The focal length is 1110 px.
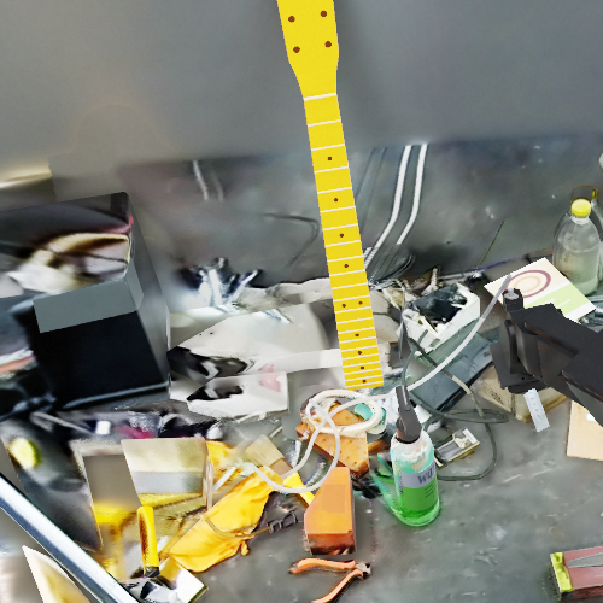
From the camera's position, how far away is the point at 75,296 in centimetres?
150.1

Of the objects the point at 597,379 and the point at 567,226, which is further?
the point at 567,226

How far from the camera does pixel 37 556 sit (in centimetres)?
153.6

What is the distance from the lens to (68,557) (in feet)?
4.982

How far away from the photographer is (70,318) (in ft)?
5.040

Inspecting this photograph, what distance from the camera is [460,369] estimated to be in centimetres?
164.0

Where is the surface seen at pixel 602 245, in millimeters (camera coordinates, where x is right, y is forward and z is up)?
(475, 1771, 89)

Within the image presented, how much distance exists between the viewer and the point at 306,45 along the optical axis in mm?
1384

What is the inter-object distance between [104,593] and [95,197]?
0.549m

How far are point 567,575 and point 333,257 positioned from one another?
0.510 metres

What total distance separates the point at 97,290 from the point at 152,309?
0.169m

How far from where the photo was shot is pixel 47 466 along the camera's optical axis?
1.630 meters

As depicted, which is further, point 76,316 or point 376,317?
point 376,317

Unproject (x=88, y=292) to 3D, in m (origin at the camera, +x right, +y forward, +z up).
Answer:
(-0.287, 1.498, 0.012)

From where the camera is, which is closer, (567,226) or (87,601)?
(87,601)

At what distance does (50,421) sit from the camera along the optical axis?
66.21 inches

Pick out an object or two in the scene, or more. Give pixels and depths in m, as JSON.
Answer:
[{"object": "coiled dark cable", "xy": [489, 469], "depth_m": 1.548}, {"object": "yellow cloth", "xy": [239, 502], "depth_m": 1.541}]

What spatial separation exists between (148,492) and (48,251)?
0.360 m
